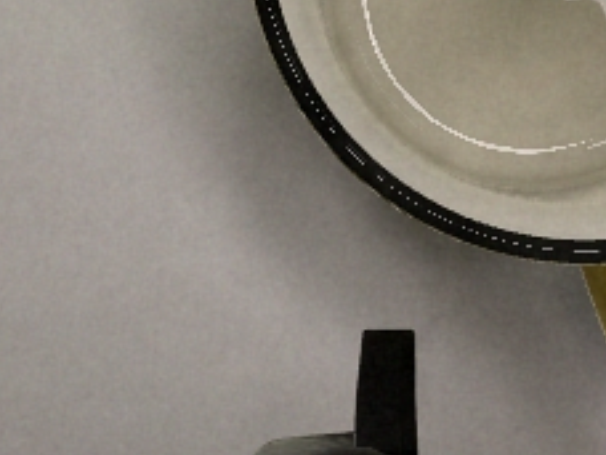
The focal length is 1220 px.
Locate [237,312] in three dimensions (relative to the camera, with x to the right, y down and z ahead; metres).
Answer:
(-0.014, 0.018, 0.263)

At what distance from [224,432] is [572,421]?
0.075 meters

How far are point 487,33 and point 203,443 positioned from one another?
10.6cm

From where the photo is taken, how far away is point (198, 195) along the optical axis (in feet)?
0.859

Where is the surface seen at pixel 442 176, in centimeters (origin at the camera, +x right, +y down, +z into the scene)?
(2.1, -0.7, 17.9)

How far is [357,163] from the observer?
0.171 m

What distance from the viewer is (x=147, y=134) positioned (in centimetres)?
26.1

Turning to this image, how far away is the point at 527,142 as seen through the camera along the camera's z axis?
0.248 m

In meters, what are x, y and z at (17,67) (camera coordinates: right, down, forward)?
(-0.061, -0.034, 0.262)

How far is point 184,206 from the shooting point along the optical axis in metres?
0.262

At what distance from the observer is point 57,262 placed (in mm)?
265

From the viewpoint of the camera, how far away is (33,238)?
265mm

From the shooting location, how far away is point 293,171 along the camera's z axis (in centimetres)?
26.0

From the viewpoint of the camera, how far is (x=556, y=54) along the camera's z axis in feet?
0.804

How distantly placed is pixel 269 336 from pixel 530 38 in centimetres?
8.3
